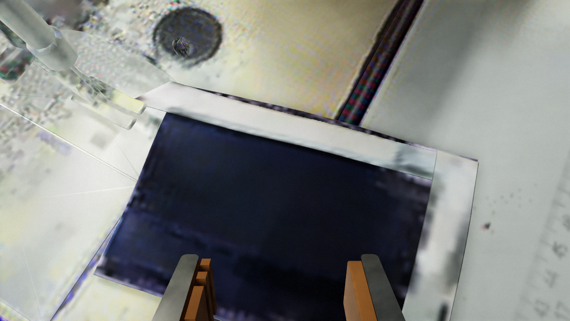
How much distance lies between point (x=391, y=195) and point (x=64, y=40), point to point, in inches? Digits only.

4.1

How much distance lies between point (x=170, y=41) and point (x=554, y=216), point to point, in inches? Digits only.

5.9

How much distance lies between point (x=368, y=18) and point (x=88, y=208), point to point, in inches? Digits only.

4.9

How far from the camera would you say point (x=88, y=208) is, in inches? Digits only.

4.7

